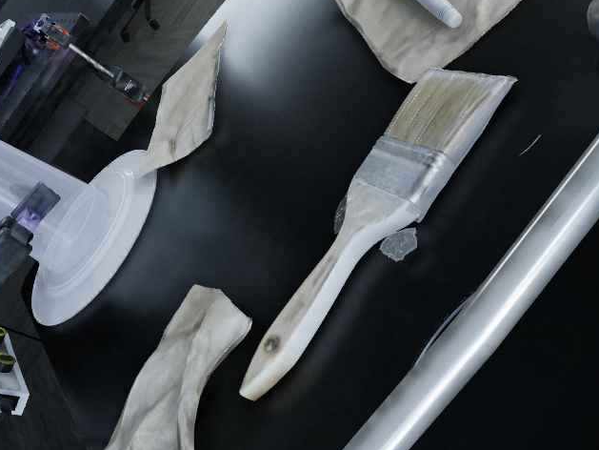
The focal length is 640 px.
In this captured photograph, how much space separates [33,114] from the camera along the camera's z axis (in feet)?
2.333

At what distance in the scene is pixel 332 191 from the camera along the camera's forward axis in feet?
1.260

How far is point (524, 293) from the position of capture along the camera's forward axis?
0.166m

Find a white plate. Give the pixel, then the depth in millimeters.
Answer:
(56, 298), 568 millimeters

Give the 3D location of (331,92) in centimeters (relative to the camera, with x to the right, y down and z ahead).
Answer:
(2.2, -9.1, 44.1)

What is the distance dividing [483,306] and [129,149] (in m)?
0.551

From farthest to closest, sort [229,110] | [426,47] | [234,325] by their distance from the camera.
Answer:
[229,110]
[426,47]
[234,325]

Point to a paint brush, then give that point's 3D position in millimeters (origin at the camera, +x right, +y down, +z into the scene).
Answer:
[444, 109], at (74, -60, 334)

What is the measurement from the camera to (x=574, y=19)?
0.322 metres

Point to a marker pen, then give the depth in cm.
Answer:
[441, 10], 37.7 cm

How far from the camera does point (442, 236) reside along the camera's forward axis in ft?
1.011

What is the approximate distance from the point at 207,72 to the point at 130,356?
0.936ft

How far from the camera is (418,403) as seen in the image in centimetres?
16.7

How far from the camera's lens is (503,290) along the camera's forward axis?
0.546 feet

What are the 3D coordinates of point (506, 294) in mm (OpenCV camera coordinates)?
(52, 18, 166)

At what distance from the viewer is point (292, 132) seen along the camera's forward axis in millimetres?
450

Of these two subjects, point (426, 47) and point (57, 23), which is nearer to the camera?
point (426, 47)

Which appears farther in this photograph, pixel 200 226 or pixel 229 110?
pixel 229 110

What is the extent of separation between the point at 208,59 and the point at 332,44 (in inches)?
7.61

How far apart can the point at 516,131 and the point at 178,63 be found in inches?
18.28
